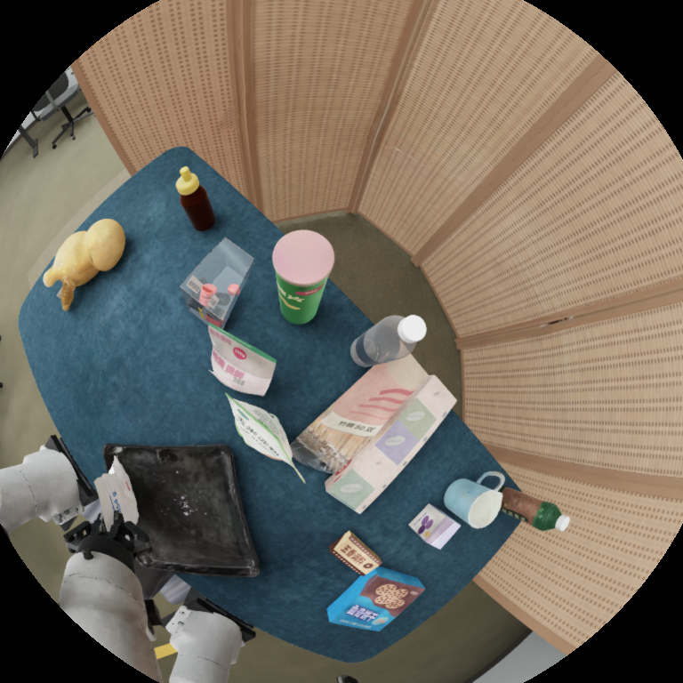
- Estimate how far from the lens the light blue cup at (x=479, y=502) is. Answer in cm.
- 44.7 centimeters
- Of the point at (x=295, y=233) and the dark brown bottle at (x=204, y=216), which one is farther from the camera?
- the dark brown bottle at (x=204, y=216)
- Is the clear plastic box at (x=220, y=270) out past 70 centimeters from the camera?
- no
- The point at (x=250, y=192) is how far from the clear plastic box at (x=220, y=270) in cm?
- 79.6 centimeters
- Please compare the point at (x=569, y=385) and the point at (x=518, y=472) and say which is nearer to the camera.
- the point at (x=569, y=385)
